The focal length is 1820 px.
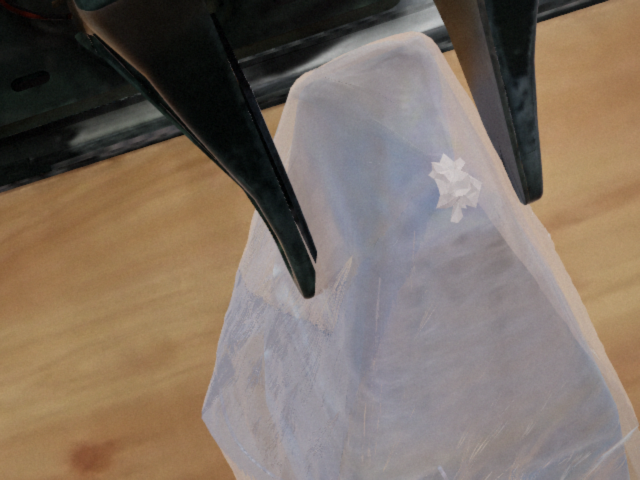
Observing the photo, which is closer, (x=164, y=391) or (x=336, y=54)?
(x=164, y=391)

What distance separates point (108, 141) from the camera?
2.425 ft

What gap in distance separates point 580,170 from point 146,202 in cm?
17.2

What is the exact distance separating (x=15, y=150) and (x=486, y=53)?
38.5cm

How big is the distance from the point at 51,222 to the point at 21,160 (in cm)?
3.0

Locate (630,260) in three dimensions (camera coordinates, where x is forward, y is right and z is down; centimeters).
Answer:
(70.3, 12.0, 0.8)

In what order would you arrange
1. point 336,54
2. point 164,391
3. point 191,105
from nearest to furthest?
point 191,105
point 164,391
point 336,54

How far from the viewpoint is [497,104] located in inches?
15.56

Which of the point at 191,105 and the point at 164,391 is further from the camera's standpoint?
the point at 164,391

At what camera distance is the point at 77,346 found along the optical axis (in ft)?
2.310

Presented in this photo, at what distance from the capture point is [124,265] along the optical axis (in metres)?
0.715

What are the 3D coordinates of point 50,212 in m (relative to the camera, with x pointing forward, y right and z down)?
(0.725, -0.107, -0.011)

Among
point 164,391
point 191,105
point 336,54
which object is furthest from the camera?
point 336,54

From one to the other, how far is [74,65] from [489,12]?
1.249ft

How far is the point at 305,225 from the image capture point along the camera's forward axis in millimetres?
393

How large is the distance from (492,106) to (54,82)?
1.164 feet

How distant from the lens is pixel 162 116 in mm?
736

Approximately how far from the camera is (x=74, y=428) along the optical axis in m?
0.692

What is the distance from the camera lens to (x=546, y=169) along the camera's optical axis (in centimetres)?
71.9

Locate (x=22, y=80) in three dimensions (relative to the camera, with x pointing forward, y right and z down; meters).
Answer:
(0.730, -0.119, -0.064)

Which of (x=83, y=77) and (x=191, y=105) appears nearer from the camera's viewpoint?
(x=191, y=105)

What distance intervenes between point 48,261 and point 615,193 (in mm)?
224

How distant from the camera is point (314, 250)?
0.399m
